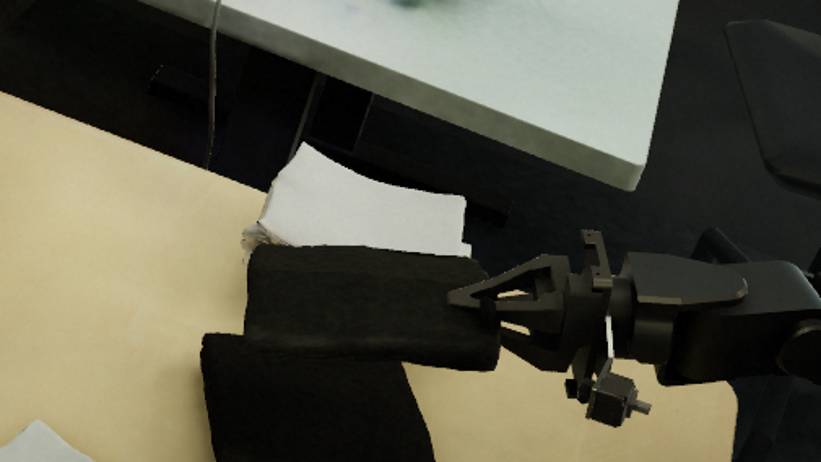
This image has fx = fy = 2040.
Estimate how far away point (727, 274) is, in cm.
138.9
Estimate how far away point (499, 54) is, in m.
2.022
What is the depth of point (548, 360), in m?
1.378
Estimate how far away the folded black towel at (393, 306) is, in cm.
138.2
